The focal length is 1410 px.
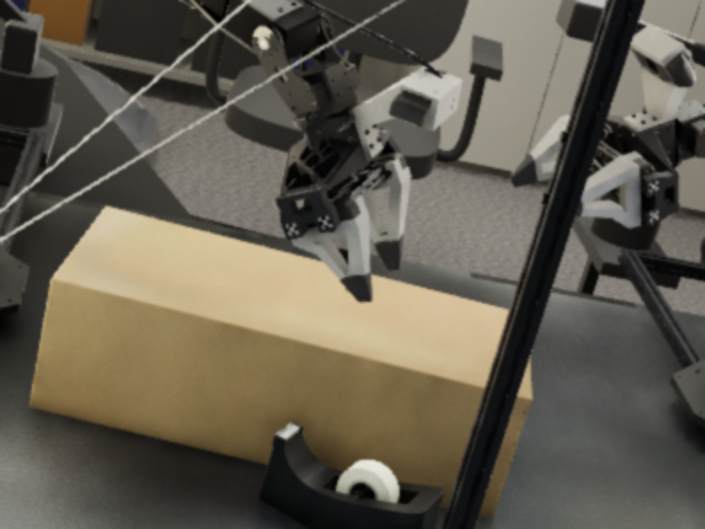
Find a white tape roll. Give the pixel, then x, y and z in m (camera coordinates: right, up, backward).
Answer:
[357,478], at (0.005, -0.179, -1.178)

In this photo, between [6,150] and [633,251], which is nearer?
[6,150]

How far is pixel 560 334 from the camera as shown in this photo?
1.693 metres

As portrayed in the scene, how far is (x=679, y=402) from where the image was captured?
159.7 centimetres

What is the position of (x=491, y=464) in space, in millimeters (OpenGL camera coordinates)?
(103, -149, -1044)

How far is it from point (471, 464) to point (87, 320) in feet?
1.251

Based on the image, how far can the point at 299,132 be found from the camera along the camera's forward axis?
9.840 ft

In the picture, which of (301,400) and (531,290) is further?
(301,400)

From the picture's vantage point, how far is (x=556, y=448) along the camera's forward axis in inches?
56.21

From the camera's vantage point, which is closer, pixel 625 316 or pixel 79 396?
pixel 79 396

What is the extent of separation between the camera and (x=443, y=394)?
1230mm

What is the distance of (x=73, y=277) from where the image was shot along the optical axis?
123.4cm

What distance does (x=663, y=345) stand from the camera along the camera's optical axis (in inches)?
68.43

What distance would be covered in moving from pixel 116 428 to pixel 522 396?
363mm

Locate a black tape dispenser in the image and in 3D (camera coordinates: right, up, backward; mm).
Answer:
(345, 519), at (-6, -212, -1174)

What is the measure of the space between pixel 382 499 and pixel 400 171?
27.5cm

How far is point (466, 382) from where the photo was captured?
122.5 centimetres

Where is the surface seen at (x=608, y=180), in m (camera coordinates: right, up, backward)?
(0.225, 0.075, -1.228)

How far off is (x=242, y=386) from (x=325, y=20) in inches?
12.86
